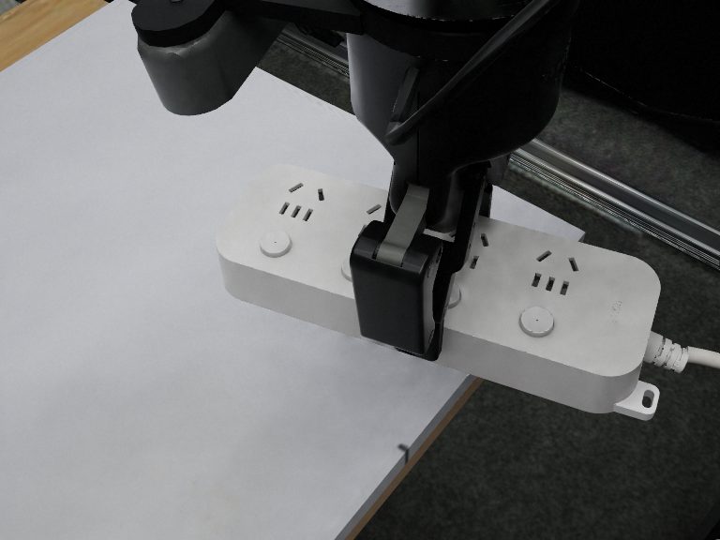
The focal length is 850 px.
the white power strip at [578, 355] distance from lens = 35.5 centimetres
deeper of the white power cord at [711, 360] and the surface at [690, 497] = The surface at [690, 497]
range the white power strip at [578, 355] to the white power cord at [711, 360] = 6.1 centimetres
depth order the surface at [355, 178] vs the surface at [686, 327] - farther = The surface at [686, 327]
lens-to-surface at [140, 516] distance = 49.2 centimetres
